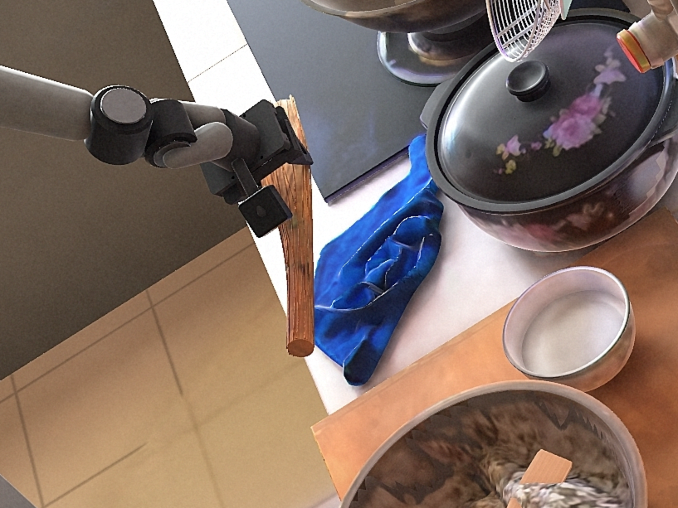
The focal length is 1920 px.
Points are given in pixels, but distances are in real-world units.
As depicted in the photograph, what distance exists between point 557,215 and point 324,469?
1193 mm

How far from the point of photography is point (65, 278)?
346.1 centimetres

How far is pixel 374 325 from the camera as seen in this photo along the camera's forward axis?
2.078m

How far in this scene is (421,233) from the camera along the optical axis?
2.134 m

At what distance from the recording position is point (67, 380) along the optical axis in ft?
11.399

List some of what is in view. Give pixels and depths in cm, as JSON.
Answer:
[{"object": "metal mixing bowl", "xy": [397, 460], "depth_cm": 183.6}, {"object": "blue cloth", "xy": [353, 303], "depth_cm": 211.4}, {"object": "light wooden spatula", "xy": [549, 469], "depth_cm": 176.8}, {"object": "black floral pot", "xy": [625, 198], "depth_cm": 194.2}]

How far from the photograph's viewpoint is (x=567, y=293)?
1.902 meters

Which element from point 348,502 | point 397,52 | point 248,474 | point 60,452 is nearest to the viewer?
point 348,502

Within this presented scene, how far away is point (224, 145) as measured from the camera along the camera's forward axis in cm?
199.5

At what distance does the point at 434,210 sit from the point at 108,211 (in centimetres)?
135.5

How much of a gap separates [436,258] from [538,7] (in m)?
0.465

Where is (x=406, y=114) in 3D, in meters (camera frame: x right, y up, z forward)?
(0.080, 0.165, 2.278)

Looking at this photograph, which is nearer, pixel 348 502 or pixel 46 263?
pixel 348 502

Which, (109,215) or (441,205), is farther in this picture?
(109,215)

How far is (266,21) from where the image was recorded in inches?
99.51

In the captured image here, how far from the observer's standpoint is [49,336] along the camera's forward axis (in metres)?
3.534

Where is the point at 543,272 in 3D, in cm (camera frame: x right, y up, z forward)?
(21.6, -1.9, 203.0)

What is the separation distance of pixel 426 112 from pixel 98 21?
3.869 feet
